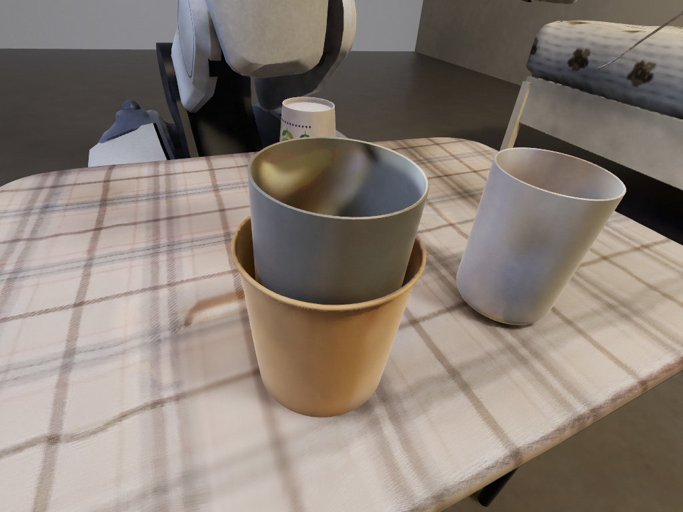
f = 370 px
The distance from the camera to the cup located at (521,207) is 0.210 metres.
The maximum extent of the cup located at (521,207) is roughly 0.120 metres.
